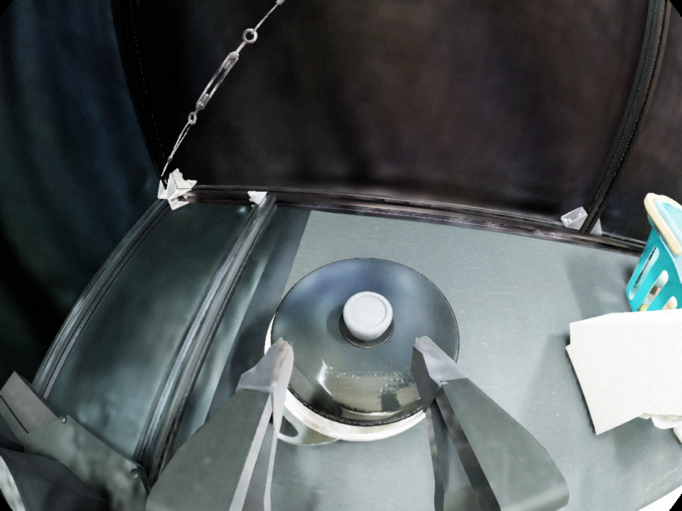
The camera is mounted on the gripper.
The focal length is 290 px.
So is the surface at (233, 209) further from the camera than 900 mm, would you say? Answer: No.
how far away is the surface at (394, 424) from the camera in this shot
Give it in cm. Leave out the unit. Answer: 17.5
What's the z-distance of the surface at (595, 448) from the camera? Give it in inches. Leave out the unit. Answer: 5.3
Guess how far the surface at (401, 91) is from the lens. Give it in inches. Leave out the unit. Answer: 10.0
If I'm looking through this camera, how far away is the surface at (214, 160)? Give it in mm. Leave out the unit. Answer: 346
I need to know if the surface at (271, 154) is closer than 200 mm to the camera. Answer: No.
